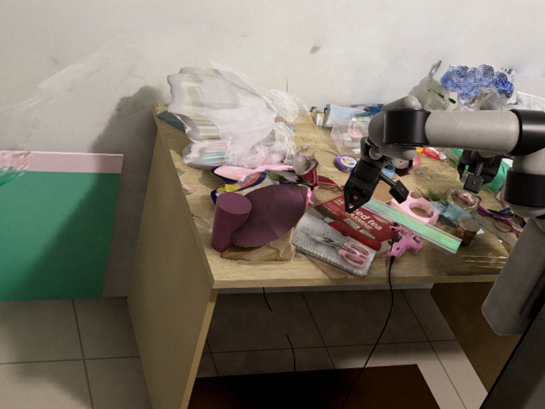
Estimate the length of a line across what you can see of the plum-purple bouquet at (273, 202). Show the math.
True span ≈ 26.4 cm
Opposite edges: (210, 237), (310, 183)
Span in pixels = sqrt((310 - 210)^2 + (237 - 183)^2) = 114 px
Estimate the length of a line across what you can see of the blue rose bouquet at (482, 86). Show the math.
True span ≈ 19.1 cm
Opposite edges: (445, 88), (514, 86)
Span in pixels = sqrt((514 - 445)^2 + (88 - 86)^2) = 69 px
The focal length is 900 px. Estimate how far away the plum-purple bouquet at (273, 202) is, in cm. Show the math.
Distance from the camera = focal length * true span / span in pixels = 900 * 26.4 / 114 = 208.4 cm
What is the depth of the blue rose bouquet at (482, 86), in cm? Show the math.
Distance from the camera = focal length * true span / span in pixels = 900 * 19.1 / 69 = 249.1 cm
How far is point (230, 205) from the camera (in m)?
1.987
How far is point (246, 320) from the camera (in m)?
3.003
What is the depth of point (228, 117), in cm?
221.3
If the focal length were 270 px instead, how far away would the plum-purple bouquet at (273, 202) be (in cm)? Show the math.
Distance from the camera = focal length * true span / span in pixels = 270 * 26.4 / 114 = 62.5 cm
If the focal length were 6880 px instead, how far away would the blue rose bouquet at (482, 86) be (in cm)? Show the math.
Distance from the camera = focal length * true span / span in pixels = 6880 * 19.1 / 69 = 1904.5 cm
